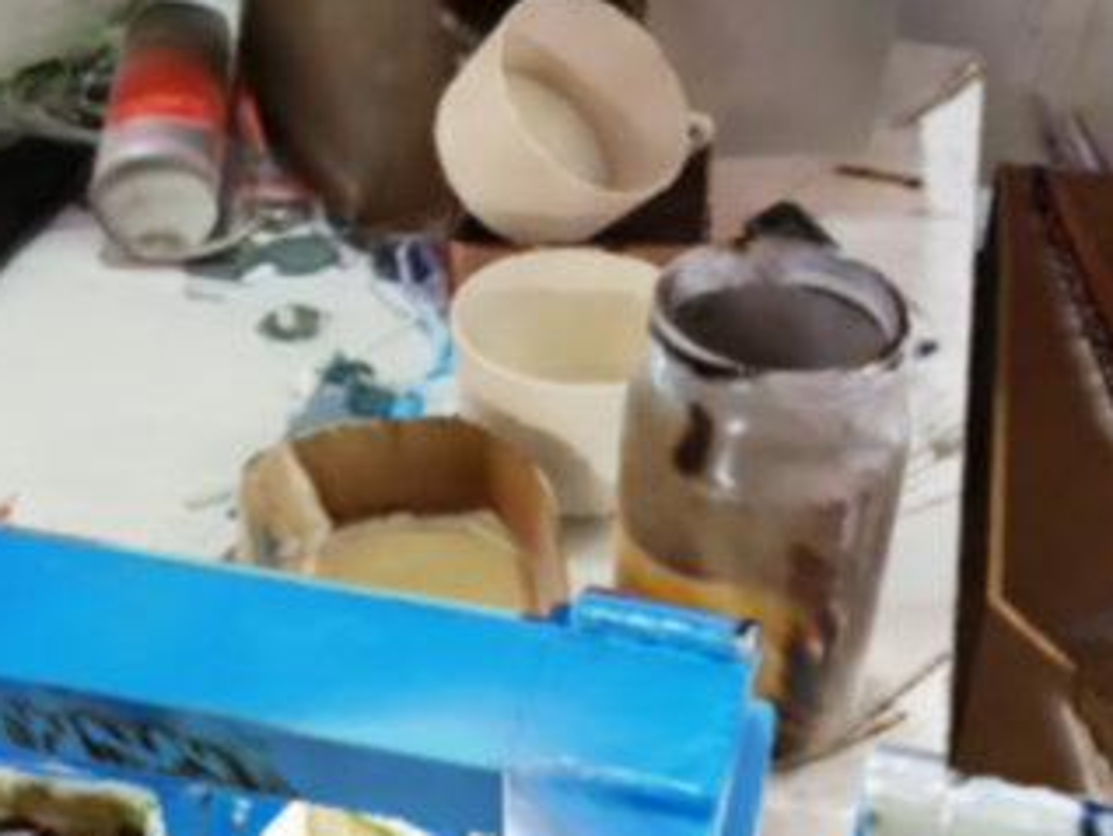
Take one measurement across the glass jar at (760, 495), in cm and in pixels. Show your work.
Real size: about 9.7 cm
Opposite edges: (619, 468), (895, 521)
Size in pixels = sqrt((895 - 619)^2 + (521 - 468)^2) = 281 px
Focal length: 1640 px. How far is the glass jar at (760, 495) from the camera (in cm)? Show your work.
Distance = focal length * real size / size in pixels = 1640 * 9.7 / 281 = 56.6 cm
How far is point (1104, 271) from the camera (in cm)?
126.5
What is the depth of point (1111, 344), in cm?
130.8
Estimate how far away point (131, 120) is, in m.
0.837
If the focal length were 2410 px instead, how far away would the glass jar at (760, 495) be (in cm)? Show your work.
Distance = focal length * real size / size in pixels = 2410 * 9.7 / 281 = 83.2 cm
